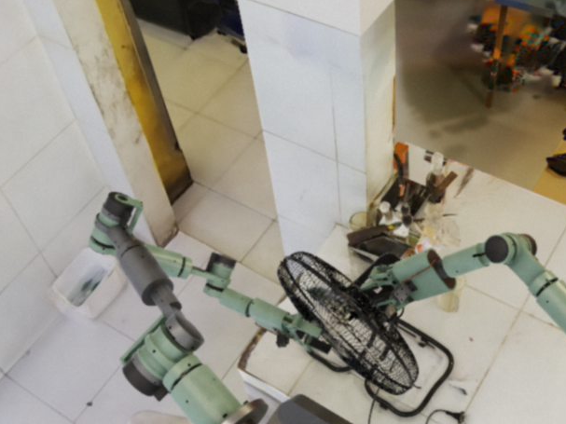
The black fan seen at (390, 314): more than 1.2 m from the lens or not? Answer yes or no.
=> Yes
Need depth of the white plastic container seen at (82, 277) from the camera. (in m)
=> 3.20
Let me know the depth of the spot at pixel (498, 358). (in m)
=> 1.91
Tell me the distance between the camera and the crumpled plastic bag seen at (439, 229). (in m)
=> 1.88
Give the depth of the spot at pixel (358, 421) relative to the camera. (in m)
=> 1.84
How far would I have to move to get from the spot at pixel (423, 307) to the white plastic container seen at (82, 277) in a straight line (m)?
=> 1.73
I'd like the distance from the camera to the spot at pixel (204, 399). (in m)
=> 1.37
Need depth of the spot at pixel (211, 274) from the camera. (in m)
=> 1.81
